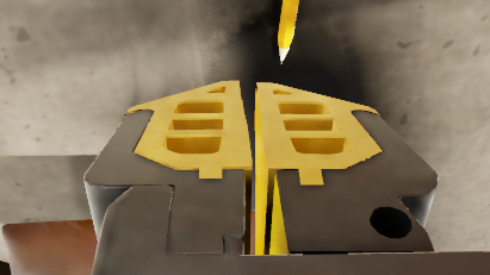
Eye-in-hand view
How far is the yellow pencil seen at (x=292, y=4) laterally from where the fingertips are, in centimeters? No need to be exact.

For the yellow pencil seen at (x=292, y=4): 2 cm to the right.

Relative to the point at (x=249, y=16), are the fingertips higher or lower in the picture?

The fingertips are lower in the picture.

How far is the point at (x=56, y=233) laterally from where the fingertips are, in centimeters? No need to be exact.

For the point at (x=56, y=233): 8 cm to the left.

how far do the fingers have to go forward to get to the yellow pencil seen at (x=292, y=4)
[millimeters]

Still 98 mm.

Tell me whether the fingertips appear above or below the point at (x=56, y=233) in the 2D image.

In the 2D image, the fingertips are above the point at (x=56, y=233).

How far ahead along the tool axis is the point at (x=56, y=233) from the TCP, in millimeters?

Approx. 50 mm.

